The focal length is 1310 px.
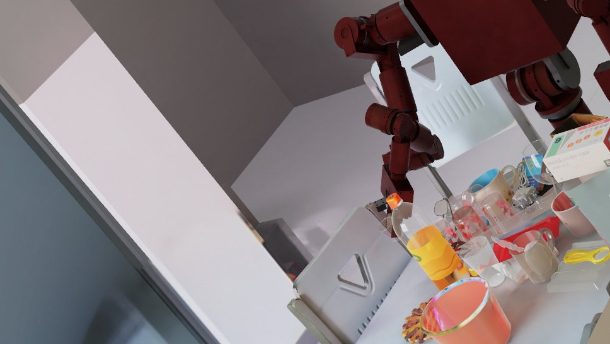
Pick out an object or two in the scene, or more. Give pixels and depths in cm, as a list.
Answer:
- orange juice bottle (418, 224): 301.2 cm
- coral pink round container (445, 318): 287.1 cm
- clear plastic cup (476, 253): 293.4 cm

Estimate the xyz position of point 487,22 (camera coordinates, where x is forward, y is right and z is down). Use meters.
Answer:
(3.165, 0.440, -0.360)

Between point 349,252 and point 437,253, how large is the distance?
1.031 ft

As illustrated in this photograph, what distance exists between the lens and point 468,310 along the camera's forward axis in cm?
288.0

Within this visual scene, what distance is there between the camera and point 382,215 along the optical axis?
132.05 inches

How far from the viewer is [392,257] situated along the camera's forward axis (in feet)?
10.988

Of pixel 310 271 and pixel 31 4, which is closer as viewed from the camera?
pixel 310 271

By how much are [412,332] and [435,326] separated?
0.673ft

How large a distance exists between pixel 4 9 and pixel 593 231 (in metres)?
2.305

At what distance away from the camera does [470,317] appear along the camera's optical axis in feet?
8.885

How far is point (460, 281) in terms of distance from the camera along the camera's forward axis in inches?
112.26

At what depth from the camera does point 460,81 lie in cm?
411.6

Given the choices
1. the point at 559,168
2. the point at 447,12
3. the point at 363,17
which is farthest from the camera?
the point at 363,17

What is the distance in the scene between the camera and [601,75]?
2774 mm

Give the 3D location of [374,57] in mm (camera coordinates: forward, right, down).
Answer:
(3445, 183, -301)

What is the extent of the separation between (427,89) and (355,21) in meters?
0.827

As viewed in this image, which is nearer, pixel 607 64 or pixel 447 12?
pixel 607 64

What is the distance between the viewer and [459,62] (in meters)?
3.279
